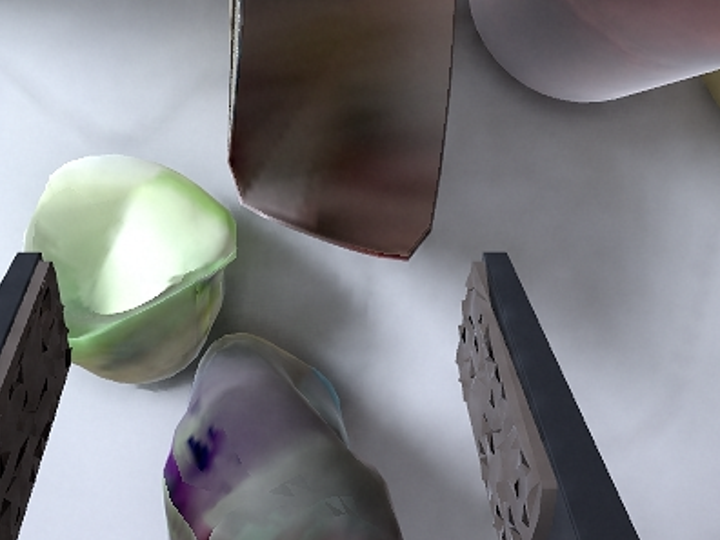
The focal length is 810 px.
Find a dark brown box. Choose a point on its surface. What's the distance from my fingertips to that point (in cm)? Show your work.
Where the fingertips would meet: pixel (263, 312), depth ≈ 14.5 cm
Dark brown box: pixel (311, 142), depth ≈ 16.6 cm
Ahead = object depth - fingertip depth = 16.6 - 14.5 = 2.1 cm
Right of the fingertips ≈ 0.9 cm
Down from the fingertips ≈ -3.1 cm
Total distance = √(ahead² + right² + down²) = √(2.1² + 0.9² + (-3.1)²) = 3.9 cm
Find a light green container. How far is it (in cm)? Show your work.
Position in the image: (148, 326)
Edge pixels: (80, 365), (168, 167)
Size in the image = √((168 - 80)² + (365 - 167)²) = 217 px
Real size ≈ 6.8 cm
Distance = focal length × real size / size in the image = 810 × 6.8 / 217 = 25.4 cm
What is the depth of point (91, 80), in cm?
28.0
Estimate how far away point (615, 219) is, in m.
0.28
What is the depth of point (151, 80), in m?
0.28
